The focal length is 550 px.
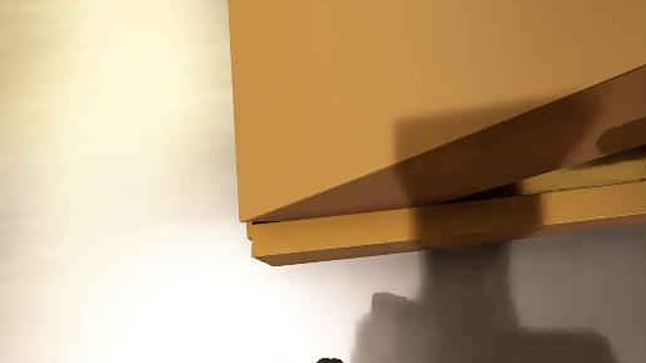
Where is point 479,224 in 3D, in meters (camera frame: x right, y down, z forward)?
(0.038, 0.010, 0.135)

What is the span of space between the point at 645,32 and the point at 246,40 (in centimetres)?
10.0

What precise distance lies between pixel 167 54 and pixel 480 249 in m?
0.13

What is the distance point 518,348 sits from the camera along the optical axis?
6.74 inches

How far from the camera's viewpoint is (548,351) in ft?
0.56

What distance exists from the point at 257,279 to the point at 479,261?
0.07 meters

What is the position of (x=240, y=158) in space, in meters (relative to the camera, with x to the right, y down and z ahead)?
(-0.021, -0.006, 0.141)

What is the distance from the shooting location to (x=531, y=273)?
0.18m

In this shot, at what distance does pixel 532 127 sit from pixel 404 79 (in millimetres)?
23

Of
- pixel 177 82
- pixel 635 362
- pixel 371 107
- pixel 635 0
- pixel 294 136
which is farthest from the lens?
pixel 177 82

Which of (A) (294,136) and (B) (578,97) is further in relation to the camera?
(A) (294,136)

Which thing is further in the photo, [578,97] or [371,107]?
[371,107]

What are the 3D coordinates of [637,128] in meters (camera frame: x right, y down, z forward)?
(0.051, -0.009, 0.089)

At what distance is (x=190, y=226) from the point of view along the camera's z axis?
0.597ft

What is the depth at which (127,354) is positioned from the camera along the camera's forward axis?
174 mm

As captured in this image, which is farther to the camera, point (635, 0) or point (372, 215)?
point (372, 215)

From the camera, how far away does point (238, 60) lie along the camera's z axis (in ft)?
0.48

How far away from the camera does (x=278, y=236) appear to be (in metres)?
0.14

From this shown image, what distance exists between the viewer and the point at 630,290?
0.17 meters

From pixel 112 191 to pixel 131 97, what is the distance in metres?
0.03

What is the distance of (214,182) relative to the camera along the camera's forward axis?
7.27 inches

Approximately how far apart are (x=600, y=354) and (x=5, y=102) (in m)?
0.21

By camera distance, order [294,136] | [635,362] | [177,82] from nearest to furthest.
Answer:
1. [294,136]
2. [635,362]
3. [177,82]
